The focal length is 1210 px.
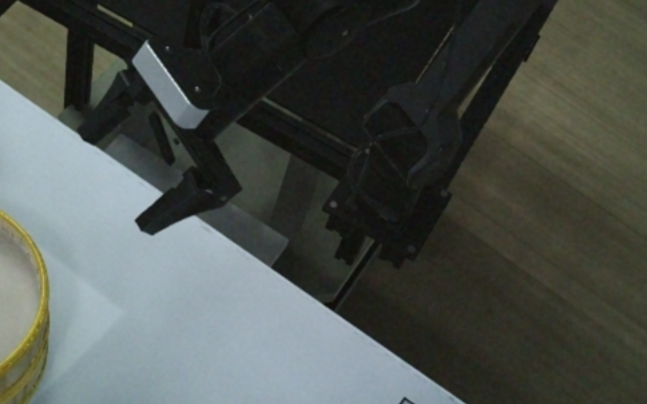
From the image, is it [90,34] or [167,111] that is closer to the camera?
[167,111]

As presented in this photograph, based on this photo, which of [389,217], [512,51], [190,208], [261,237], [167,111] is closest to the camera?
[167,111]

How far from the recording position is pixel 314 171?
172.0 centimetres

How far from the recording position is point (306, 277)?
185.8 cm

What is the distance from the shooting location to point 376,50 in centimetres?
161.1

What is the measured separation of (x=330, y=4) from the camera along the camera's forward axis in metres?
0.976

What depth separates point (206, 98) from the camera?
3.105ft

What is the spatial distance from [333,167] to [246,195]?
420 mm

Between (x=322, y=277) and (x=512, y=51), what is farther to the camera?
(x=322, y=277)

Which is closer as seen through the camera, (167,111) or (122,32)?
(167,111)

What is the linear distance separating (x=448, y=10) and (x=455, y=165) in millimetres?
285

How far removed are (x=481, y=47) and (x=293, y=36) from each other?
30.3cm

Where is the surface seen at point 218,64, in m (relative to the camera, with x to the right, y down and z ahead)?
(-0.086, -0.113, 0.997)

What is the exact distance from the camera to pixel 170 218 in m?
1.023

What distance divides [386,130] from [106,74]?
0.811m

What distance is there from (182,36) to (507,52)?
43.3 centimetres

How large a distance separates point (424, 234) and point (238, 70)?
0.491 meters

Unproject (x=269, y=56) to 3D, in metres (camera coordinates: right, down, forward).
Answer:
(-0.044, -0.118, 0.990)

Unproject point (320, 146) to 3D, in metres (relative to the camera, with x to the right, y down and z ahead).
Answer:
(-0.004, -0.069, 1.517)

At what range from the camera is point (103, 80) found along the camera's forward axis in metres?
1.984

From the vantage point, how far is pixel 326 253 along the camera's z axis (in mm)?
1889

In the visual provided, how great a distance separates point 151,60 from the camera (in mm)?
954

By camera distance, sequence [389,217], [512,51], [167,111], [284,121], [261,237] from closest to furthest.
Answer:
[167,111]
[389,217]
[284,121]
[512,51]
[261,237]
